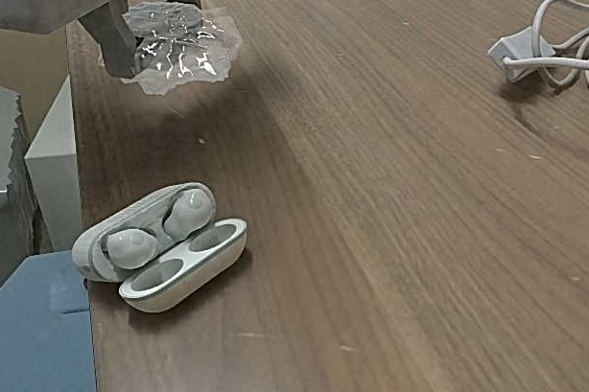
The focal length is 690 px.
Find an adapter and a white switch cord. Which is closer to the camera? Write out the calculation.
Adapter: at (175, 54), depth ~ 32.8 cm
White switch cord: at (502, 54), depth ~ 40.1 cm
Compare the depths: 32.8 < 40.1
Closer: adapter
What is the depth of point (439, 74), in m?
0.443
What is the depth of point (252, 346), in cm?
25.5
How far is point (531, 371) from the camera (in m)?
0.243
